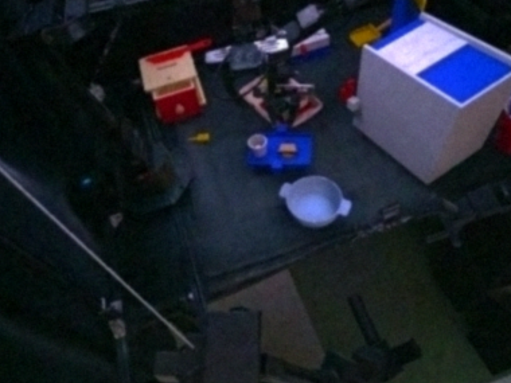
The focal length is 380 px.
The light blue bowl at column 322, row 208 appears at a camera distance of 860 millimetres.
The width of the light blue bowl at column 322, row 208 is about 123 millimetres.
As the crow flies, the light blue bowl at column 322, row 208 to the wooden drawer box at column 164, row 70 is 584 millimetres.
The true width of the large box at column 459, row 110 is 314 millimetres.
